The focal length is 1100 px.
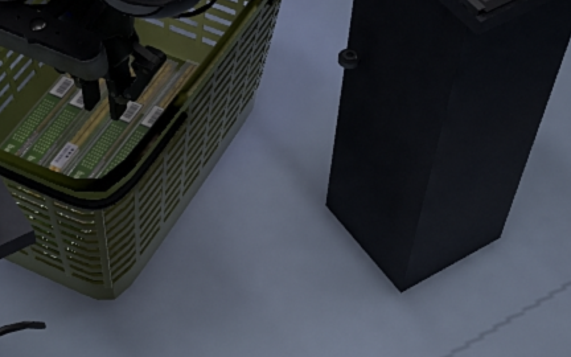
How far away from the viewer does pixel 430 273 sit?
1.136 m

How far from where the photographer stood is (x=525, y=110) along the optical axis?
100.2cm

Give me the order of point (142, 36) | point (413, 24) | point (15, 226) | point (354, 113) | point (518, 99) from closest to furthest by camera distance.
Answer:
point (15, 226)
point (413, 24)
point (518, 99)
point (354, 113)
point (142, 36)

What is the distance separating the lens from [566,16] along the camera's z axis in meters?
0.925

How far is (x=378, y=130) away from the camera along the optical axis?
1.026 m

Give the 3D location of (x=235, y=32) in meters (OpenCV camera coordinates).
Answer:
(-0.046, -0.134, 1.017)

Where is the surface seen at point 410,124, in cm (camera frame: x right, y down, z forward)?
(10.9, -4.7, 97.4)

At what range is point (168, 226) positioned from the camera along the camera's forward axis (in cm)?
114.7

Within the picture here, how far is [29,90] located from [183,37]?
0.190m

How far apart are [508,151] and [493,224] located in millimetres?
125

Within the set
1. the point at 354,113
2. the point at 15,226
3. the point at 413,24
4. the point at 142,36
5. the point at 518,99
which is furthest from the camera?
the point at 142,36

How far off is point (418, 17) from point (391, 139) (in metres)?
0.151

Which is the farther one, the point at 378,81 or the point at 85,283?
the point at 85,283

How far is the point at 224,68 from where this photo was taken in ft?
3.528

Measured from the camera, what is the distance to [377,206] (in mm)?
1093

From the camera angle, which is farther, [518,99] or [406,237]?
[406,237]

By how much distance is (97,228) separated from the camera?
96.7 cm

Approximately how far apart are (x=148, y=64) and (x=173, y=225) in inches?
8.78

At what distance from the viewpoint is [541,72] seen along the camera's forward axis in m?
0.968

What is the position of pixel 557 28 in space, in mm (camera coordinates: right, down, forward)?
(225, -124, 930)

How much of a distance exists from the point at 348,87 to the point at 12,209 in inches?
18.92

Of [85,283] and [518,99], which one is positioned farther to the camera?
[85,283]

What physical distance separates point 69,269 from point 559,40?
0.501 metres
